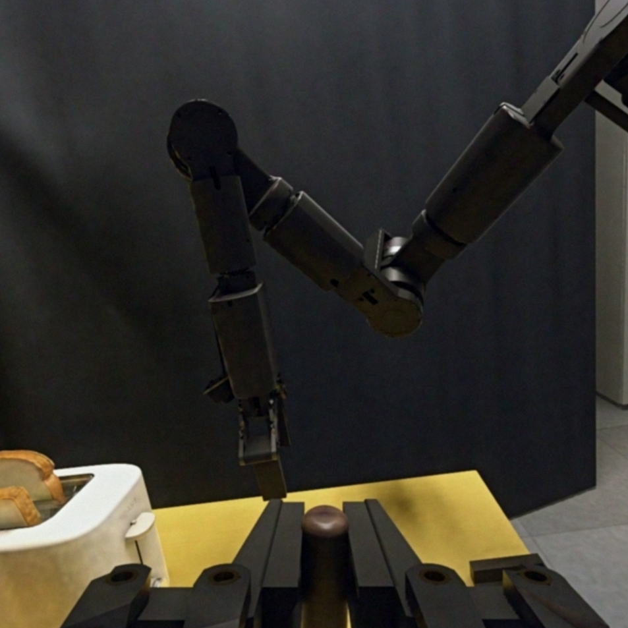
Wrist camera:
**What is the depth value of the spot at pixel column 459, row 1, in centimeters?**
Estimated at 112.3 cm.

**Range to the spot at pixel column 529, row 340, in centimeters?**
Looks like 136.8 cm.

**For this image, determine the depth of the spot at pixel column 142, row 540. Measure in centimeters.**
It's about 41.9 cm away.

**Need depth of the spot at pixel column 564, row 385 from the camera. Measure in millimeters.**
1441 mm.

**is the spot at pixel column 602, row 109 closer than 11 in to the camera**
no

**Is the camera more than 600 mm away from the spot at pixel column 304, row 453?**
yes

